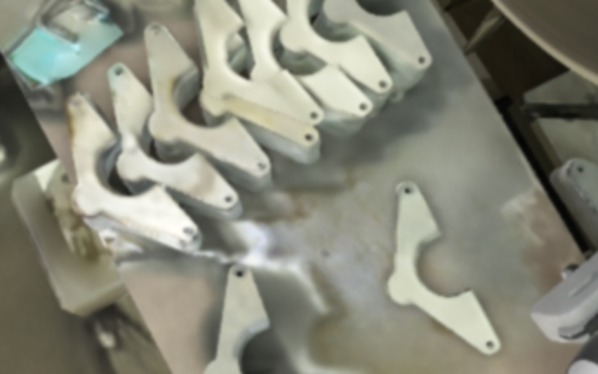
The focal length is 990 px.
pixel x=138, y=327 depth value: 184.6 cm
measured distance pixel x=230, y=61 to pixel x=461, y=293: 34.9 cm
pixel x=341, y=347 depth value: 106.5 cm
depth reading for pixel x=230, y=61: 106.5 cm
Euclidean pixel x=51, y=367–pixel x=341, y=347: 92.2 cm
camera depth of pixel x=461, y=293: 107.8 cm
pixel x=392, y=173 camera distance: 110.6 cm
